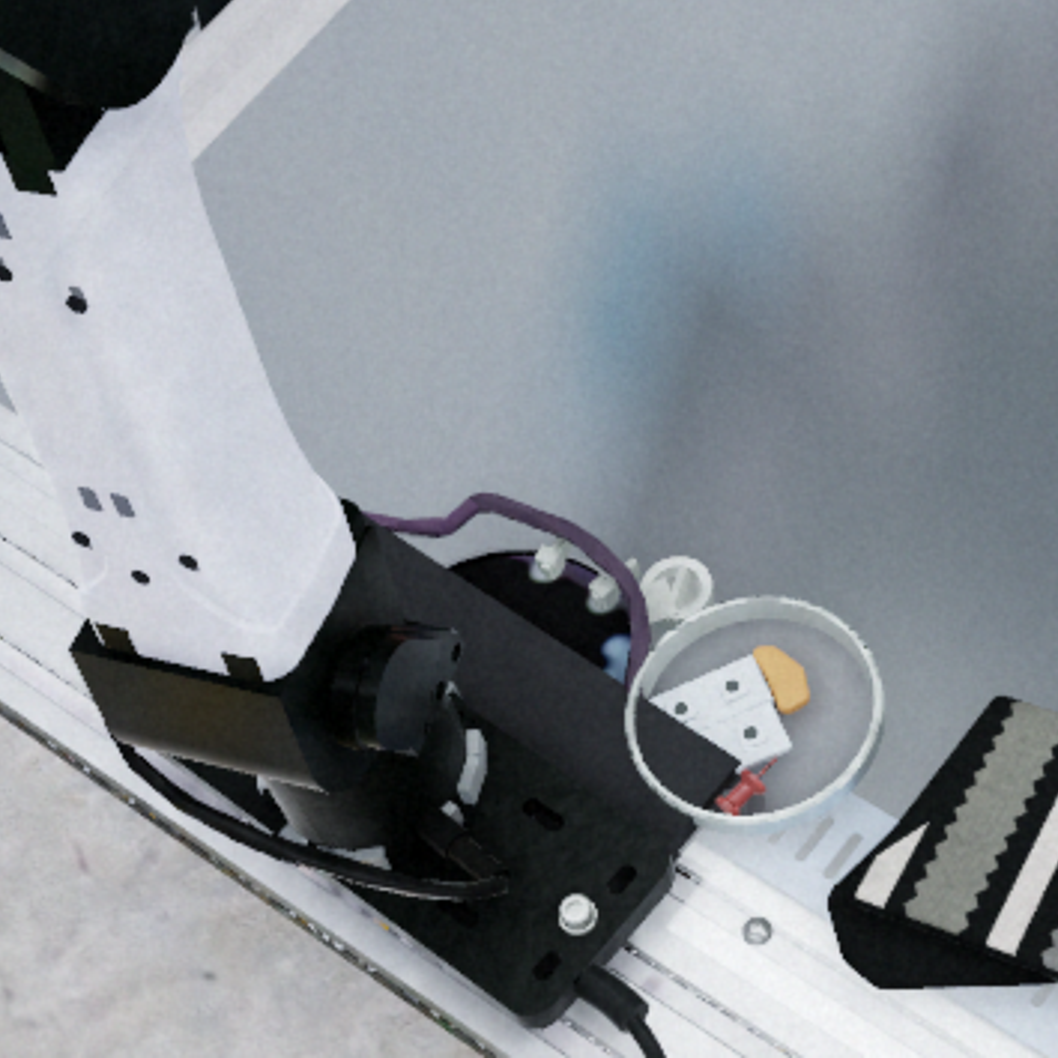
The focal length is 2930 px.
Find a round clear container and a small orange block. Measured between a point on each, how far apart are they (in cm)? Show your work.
Round clear container: at (829, 772), depth ≈ 91.5 cm
Small orange block: at (790, 688), depth ≈ 92.9 cm
Offset in the image plane ≈ 2.8 cm
Depth offset = 92.9 - 91.5 = 1.4 cm
Total distance = sqrt(offset in the image plane^2 + depth offset^2) = sqrt(2.8^2 + 1.4^2) = 3.1 cm
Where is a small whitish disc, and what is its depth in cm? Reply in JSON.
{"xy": [670, 608], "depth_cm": 95.3}
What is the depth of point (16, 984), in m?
0.93
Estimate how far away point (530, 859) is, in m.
0.90
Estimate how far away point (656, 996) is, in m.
0.90
